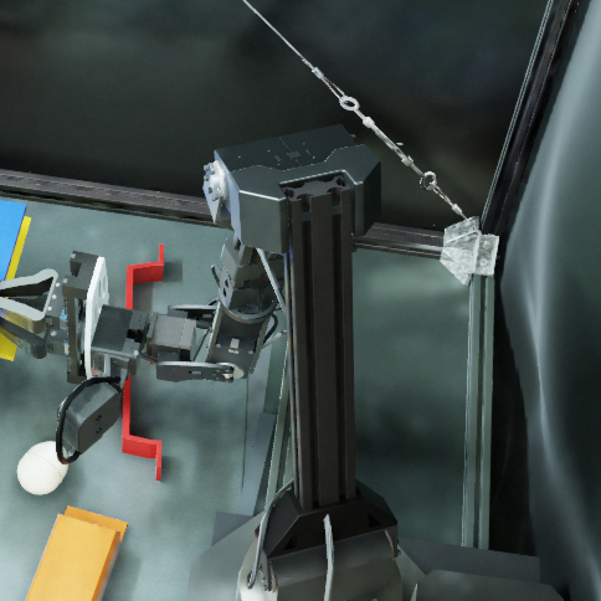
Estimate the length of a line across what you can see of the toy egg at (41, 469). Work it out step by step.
Real size ≈ 4.1 cm
Edges: (29, 448), (53, 490)
Size in the image = √((53 - 29)² + (490 - 448)²) = 48 px
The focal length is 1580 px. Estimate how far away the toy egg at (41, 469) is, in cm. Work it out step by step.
Depth = focal length × real size / size in the image = 1580 × 4.1 / 48 = 135.0 cm
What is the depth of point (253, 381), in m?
1.44
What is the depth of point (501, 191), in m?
1.44
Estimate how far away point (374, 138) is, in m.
1.45
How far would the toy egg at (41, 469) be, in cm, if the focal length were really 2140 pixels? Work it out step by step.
Depth = focal length × real size / size in the image = 2140 × 4.1 / 48 = 182.8 cm
